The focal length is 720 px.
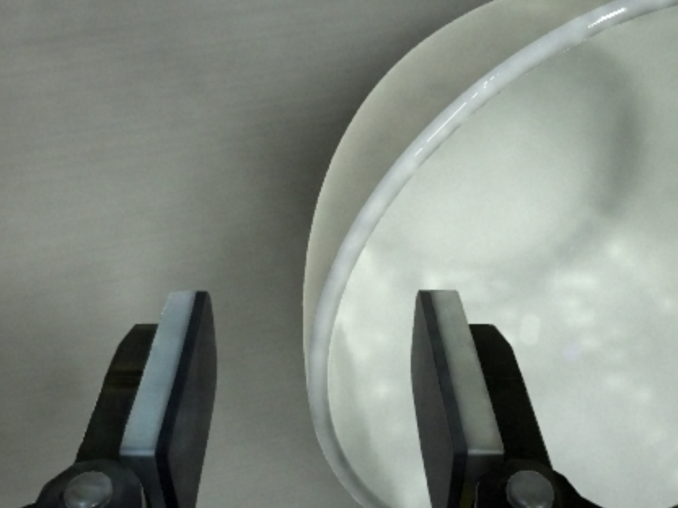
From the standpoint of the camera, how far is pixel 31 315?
192 mm

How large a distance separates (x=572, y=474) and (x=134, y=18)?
0.499 feet

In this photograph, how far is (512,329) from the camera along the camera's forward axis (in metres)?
0.208

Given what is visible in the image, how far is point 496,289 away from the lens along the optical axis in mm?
214

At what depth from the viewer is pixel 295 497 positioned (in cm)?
25.7

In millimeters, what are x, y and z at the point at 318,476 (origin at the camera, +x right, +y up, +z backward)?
(-7, -77, -254)

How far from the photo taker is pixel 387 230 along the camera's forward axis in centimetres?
19.6

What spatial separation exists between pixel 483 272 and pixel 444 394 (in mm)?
117

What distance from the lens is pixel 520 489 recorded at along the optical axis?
0.084m

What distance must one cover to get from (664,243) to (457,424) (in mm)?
128

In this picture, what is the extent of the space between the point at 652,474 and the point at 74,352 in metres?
0.155

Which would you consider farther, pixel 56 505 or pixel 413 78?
pixel 413 78

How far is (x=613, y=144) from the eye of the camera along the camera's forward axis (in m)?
0.198

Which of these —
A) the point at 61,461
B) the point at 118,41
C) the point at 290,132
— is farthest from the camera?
the point at 61,461

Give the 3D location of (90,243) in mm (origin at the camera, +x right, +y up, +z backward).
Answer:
(-64, 3, -185)

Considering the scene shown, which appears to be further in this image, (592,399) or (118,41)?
(592,399)

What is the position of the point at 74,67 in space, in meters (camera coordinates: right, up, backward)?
(-0.060, 0.042, -0.160)

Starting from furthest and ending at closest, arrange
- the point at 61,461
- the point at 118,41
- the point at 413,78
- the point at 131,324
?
the point at 61,461 → the point at 131,324 → the point at 118,41 → the point at 413,78

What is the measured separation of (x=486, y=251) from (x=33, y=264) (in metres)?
0.124

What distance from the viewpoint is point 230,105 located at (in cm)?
17.3

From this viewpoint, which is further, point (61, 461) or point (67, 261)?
point (61, 461)

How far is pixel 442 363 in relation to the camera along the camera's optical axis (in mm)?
105

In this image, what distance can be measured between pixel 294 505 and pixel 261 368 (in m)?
0.067
